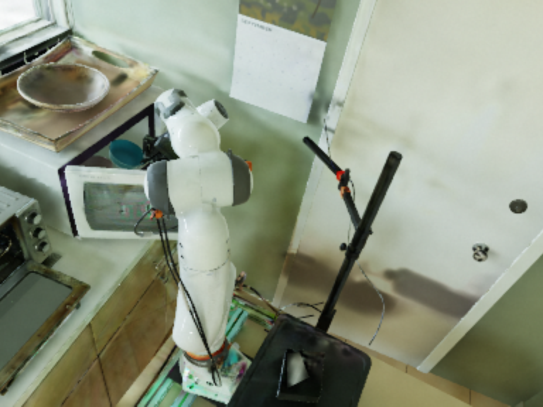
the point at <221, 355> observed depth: 1.19 meters.
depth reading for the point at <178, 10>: 1.48 meters.
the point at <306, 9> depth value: 1.30 meters.
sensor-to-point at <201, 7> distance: 1.44 meters.
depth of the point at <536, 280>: 1.63 meters.
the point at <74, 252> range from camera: 1.39 meters.
